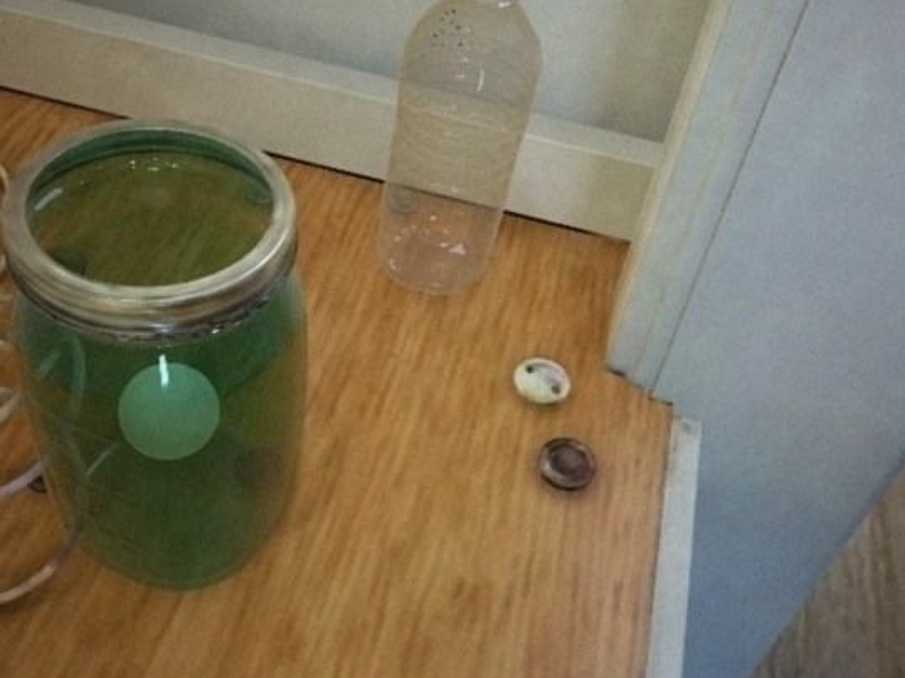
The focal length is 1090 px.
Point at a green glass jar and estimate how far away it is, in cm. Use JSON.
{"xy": [207, 413], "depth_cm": 34.8}
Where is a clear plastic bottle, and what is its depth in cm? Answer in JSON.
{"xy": [439, 177], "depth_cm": 49.3}
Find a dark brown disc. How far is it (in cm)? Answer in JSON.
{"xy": [557, 461], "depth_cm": 50.1}
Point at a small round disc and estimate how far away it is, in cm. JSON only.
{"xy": [535, 386], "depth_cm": 52.9}
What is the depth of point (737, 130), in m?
0.430
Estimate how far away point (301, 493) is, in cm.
47.0
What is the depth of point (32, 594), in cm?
41.9
